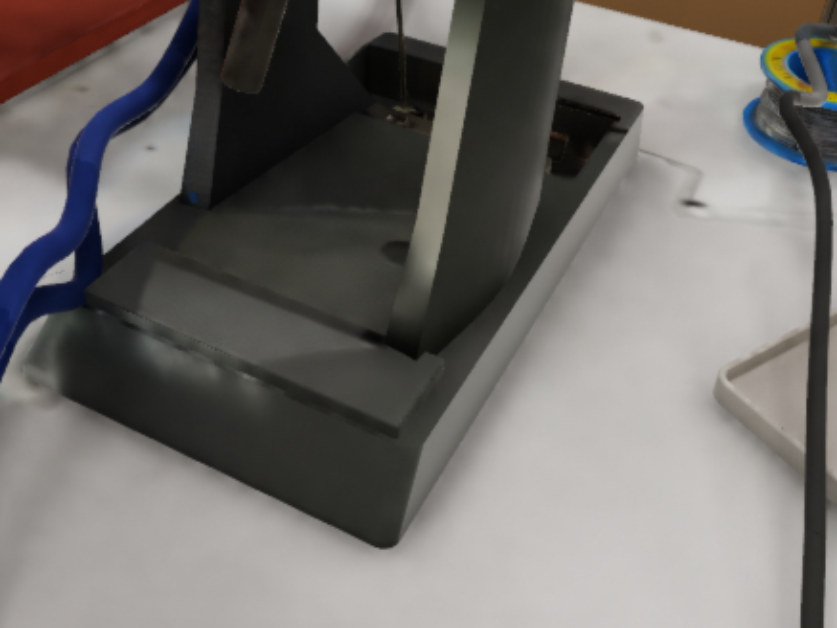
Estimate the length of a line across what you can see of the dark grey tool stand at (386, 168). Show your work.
Actual size: about 8.9 cm
Edge pixels: (193, 97), (585, 241)
Size in the image = sqrt((585 - 193)^2 + (241 - 97)^2) = 418 px
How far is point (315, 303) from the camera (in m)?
0.179
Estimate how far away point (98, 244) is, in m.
0.183
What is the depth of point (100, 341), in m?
0.175
